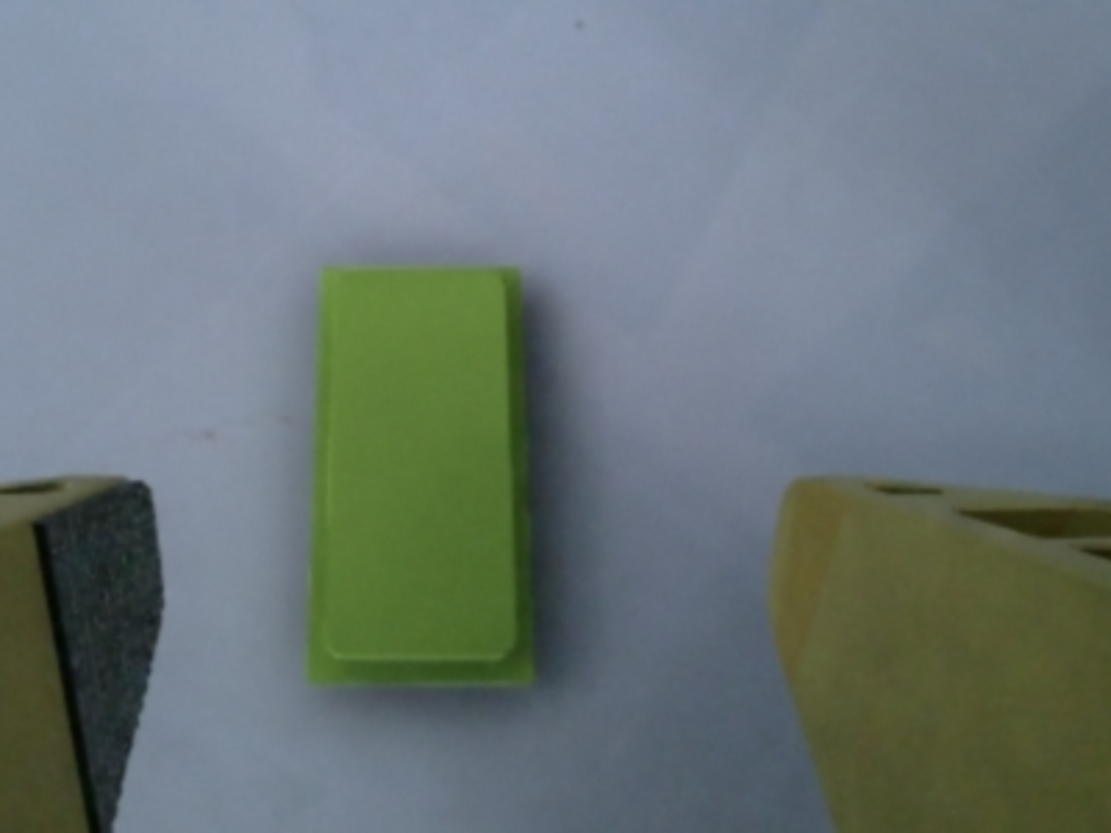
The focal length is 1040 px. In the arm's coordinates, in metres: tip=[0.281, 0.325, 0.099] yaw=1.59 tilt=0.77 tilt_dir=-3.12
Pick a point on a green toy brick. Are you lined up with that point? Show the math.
Green toy brick: pixel (401, 603)
Where the gripper would land if lowered straight down: (450, 608)
Gap right in the image ≈ -0.007 m
Gap up in the image ≈ 0.000 m
Image right, in the arm's axes = (cos(yaw), sin(yaw)) = (cos(1.59), sin(1.59)) = (-0.019, 1.000)
Image up, in the arm's axes = (-sin(yaw), cos(yaw)) = (-1.000, -0.019)
Move = gap right · image right + gap up · image up = -0.007 · (-0.019, 1.000) + 0.000 · (-1.000, -0.019) = (0.000, -0.007) m
Target = tip + move = (0.281, 0.325) + (0.000, -0.007) = (0.281, 0.318) m
Distance to move = √(0.000² + (-0.007)²) = 0.007 m
Lined up (within 0.02 m)? 0.007 < 0.02, so yes
